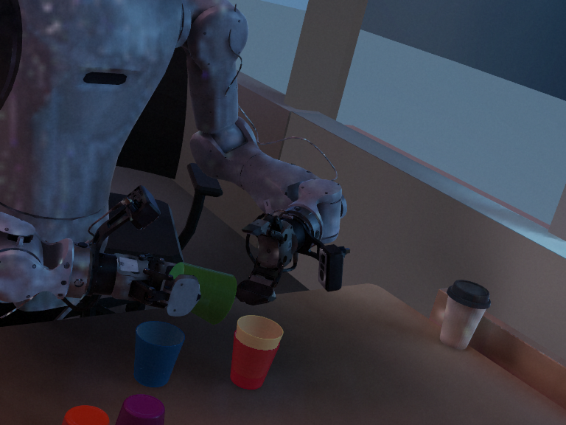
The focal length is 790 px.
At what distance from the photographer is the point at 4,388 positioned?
3.763 feet

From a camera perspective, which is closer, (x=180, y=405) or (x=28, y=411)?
(x=28, y=411)

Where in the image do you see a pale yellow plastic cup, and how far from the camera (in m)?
[252,337], 1.257 m

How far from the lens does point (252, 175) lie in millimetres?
1484

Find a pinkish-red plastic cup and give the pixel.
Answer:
(244, 357)

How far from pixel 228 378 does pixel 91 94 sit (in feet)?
1.672

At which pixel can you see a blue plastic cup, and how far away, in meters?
[151,351], 1.206 meters

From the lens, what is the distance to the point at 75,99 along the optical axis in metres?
1.214

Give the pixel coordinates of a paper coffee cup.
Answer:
(461, 324)

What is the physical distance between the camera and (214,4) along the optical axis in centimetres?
136.1

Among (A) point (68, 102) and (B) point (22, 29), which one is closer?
(B) point (22, 29)

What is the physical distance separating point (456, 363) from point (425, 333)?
0.114 meters

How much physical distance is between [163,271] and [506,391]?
0.750 metres

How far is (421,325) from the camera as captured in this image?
1.710 meters

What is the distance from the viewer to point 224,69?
1.442m

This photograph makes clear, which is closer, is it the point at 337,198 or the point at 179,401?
the point at 179,401

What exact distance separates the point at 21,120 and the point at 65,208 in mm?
174

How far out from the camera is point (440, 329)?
1.712 meters

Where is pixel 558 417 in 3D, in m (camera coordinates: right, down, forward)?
(0.512, 0.379, 1.469)

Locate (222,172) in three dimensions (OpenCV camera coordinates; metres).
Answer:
(-0.120, -0.080, 1.569)

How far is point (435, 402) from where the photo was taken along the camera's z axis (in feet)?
4.626
